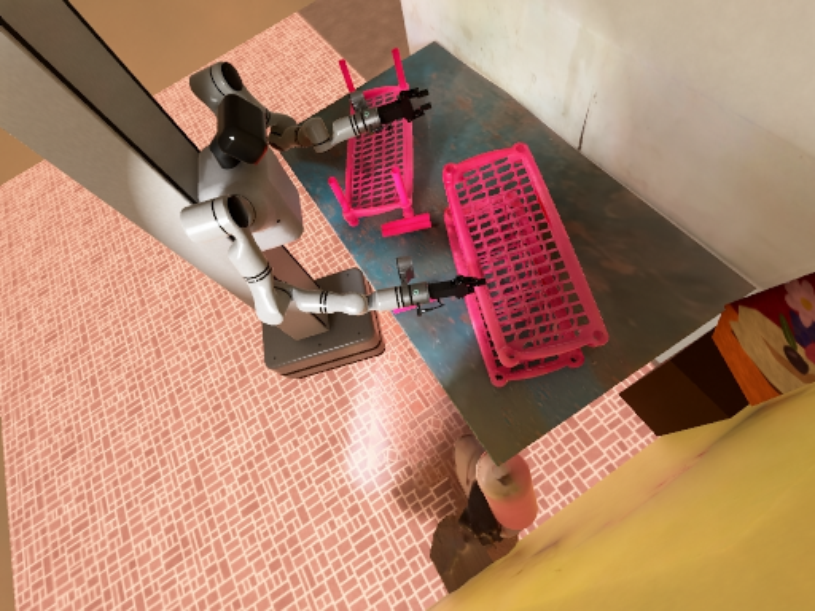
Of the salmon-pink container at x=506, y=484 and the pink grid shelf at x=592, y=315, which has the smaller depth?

The pink grid shelf.

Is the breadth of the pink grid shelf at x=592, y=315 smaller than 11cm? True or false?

False.

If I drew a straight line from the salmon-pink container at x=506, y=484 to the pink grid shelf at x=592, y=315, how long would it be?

60.1cm.

